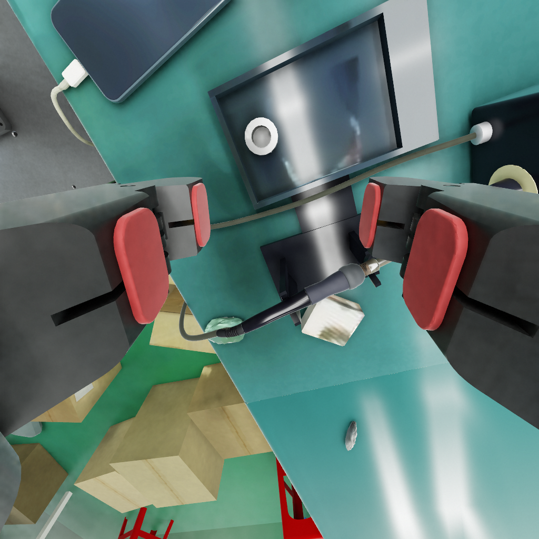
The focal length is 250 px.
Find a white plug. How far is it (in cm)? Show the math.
Location: (74, 70)
Opposite edges: (66, 81), (82, 66)
Size in the image = √((82 − 66)² + (81 − 66)²) = 22 px
True size ≈ 2.0 cm
Depth = focal length × true size / size in the image = 250 × 2.0 / 22 = 22.7 cm
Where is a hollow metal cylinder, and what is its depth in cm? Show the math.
Location: (260, 129)
Opposite edges: (244, 136), (277, 136)
Size in the image = 277 − 244 = 33 px
True size ≈ 2.9 cm
Depth = focal length × true size / size in the image = 250 × 2.9 / 33 = 22.0 cm
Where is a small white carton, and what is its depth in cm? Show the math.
Location: (335, 326)
Opposite edges: (306, 309), (356, 327)
Size in the image = √((356 − 306)² + (327 − 309)²) = 53 px
True size ≈ 6.3 cm
Depth = focal length × true size / size in the image = 250 × 6.3 / 53 = 29.7 cm
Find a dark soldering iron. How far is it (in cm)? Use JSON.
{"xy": [346, 278], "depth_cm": 21.4}
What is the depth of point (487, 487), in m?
0.466
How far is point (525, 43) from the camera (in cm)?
19.8
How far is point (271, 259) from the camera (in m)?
0.283
